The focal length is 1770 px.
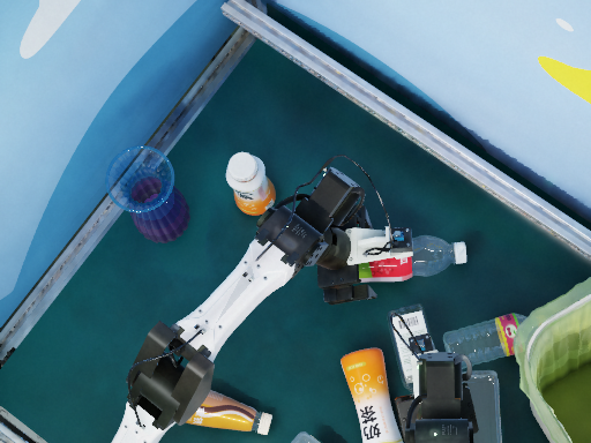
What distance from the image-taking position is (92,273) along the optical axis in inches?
103.44

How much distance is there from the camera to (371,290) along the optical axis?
8.161ft

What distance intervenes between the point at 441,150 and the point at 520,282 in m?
0.226

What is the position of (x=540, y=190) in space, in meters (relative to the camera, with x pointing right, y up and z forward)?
(0.351, 0.044, 2.528)

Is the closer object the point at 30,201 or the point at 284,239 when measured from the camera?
the point at 284,239

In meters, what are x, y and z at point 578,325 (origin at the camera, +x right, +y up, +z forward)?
(0.372, -0.137, 2.321)

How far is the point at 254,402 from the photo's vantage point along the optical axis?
2.562 m

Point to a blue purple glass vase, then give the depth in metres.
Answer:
(127, 185), 2.460 metres

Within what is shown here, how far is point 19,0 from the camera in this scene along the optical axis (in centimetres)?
205.2

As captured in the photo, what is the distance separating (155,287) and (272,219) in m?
0.367

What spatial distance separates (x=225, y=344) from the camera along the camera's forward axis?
2586mm

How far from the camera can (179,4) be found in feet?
8.178

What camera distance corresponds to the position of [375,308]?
2.581 meters

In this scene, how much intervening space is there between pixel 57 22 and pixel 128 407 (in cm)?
50.7

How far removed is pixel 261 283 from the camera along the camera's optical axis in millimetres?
2271

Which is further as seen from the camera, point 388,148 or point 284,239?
point 388,148

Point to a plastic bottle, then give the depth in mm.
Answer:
(366, 388), 2497 mm

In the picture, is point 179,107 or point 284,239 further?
point 179,107

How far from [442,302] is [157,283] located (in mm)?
421
